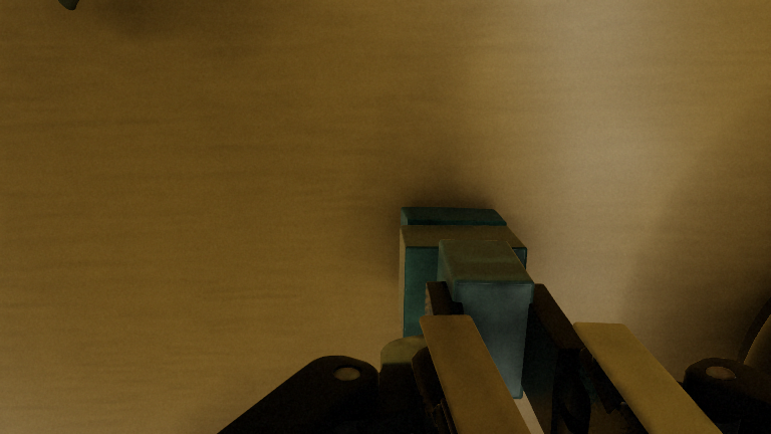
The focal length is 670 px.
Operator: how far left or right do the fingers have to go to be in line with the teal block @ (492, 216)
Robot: right 1.7 cm
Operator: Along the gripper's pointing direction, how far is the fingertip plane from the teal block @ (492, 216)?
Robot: 6.8 cm
